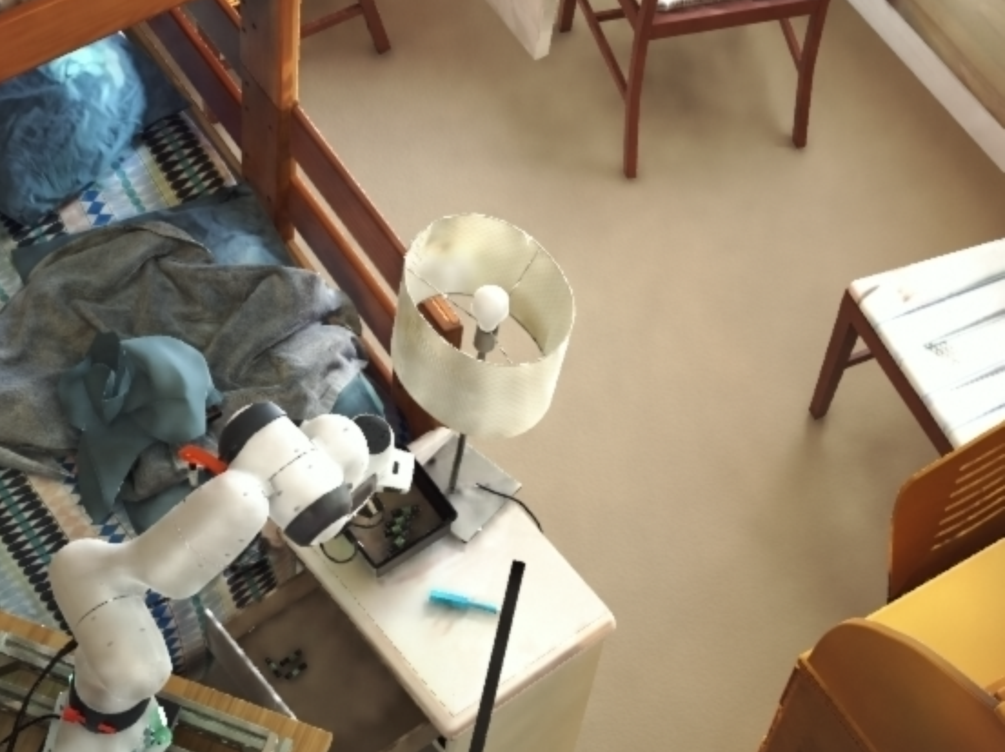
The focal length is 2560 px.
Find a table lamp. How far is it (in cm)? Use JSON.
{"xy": [484, 257], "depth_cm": 398.5}
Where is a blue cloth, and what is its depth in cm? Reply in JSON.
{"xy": [113, 396], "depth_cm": 436.9}
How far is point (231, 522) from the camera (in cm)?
349.4
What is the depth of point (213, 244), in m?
4.555
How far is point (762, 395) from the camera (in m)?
5.327
